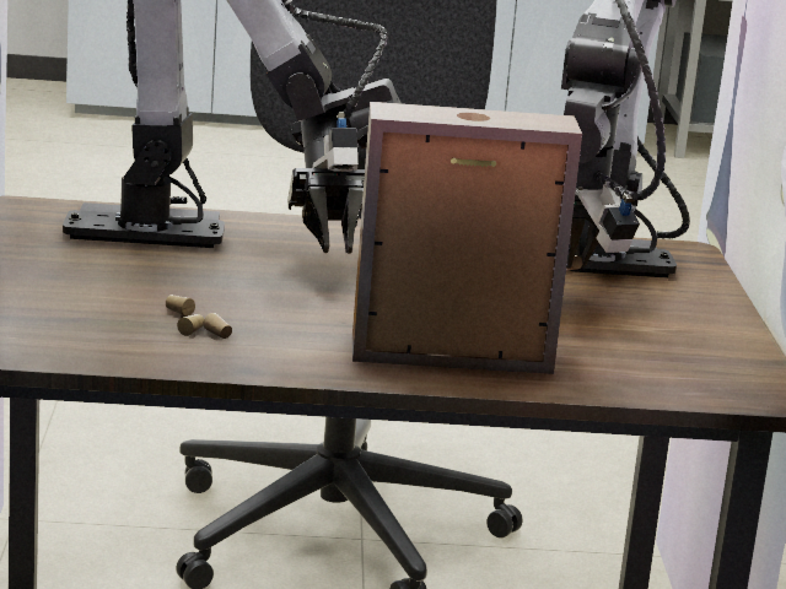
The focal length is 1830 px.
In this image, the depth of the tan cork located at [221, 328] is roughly 201 centimetres.
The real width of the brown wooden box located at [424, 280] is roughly 22 centimetres.
